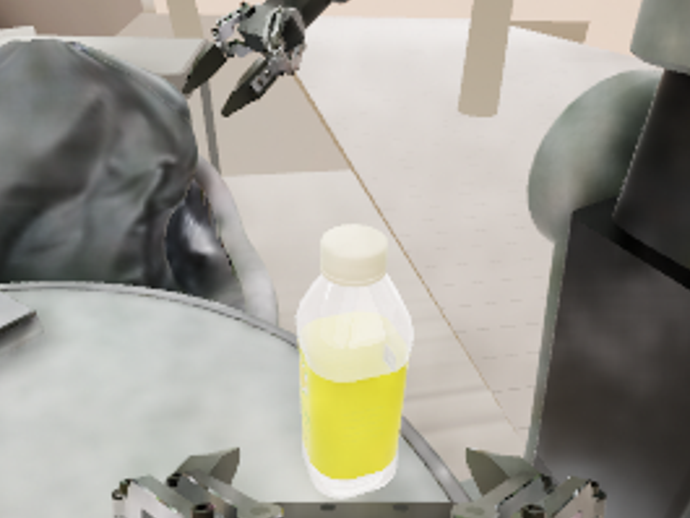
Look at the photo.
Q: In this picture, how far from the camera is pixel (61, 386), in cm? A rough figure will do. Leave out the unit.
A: 39
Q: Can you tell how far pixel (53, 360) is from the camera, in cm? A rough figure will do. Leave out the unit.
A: 42
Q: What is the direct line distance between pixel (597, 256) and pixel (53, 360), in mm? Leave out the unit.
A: 448
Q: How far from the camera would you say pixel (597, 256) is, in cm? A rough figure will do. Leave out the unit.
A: 34
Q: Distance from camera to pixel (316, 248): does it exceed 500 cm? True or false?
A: false
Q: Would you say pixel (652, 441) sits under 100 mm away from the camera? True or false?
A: false
